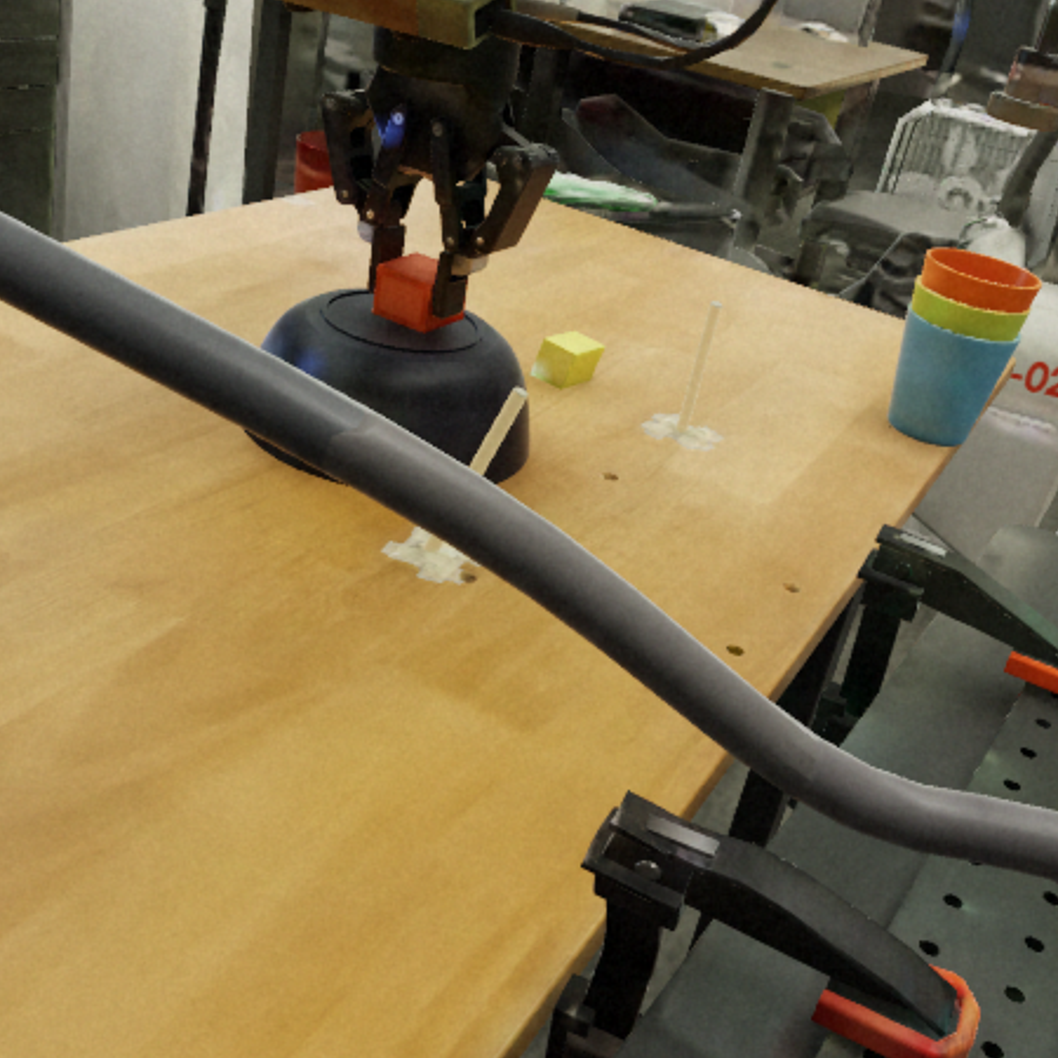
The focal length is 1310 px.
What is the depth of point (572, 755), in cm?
52.5
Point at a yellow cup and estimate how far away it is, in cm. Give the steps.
Location: (998, 330)
Opposite edges: (912, 296), (1020, 329)
Apparent size = √((1020 − 912)² + (329 − 296)²) = 113 px
True size ≈ 7.3 cm
Distance from the camera = focal length × true size / apparent size = 1310 × 7.3 / 113 = 84.6 cm
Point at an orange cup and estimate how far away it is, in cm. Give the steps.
Location: (946, 273)
Opposite edges: (924, 267), (1036, 295)
Apparent size = √((1036 − 924)² + (295 − 267)²) = 115 px
True size ≈ 7.4 cm
Distance from the camera = focal length × true size / apparent size = 1310 × 7.4 / 115 = 84.3 cm
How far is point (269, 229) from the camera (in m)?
1.047
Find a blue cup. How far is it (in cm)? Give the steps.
Location: (927, 370)
Opposite edges: (895, 368), (991, 393)
Apparent size = √((991 − 895)² + (393 − 368)²) = 99 px
True size ≈ 6.5 cm
Distance from the camera = focal length × true size / apparent size = 1310 × 6.5 / 99 = 86.0 cm
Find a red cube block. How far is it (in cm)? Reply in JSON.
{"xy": [396, 299], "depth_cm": 71.4}
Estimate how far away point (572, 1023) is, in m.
0.395
